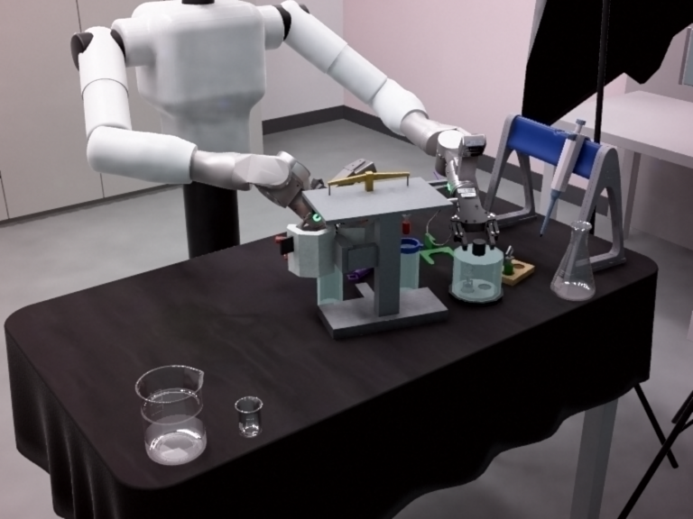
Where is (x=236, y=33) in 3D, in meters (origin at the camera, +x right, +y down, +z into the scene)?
(-0.238, -0.490, 1.806)

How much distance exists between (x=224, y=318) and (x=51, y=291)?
1955 millimetres

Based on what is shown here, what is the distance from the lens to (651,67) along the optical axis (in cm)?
222.2

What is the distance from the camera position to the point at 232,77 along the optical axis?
183.5 centimetres

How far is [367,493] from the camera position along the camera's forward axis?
1362mm

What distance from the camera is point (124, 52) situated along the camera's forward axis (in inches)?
68.04

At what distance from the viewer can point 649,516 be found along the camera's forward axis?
6.969ft

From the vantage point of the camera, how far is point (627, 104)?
3274mm

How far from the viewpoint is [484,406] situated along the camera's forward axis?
148.3cm

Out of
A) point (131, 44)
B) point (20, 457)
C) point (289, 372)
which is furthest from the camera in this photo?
point (20, 457)

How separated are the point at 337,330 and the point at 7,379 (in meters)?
1.668

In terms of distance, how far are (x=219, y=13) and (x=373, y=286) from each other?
2.211ft

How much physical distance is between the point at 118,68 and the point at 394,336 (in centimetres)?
77.2

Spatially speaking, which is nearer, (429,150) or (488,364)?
(488,364)

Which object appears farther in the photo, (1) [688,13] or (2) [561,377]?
(1) [688,13]

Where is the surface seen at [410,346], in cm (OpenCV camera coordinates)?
(11.0, 15.1, 144.7)

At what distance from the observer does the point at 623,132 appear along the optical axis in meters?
2.925
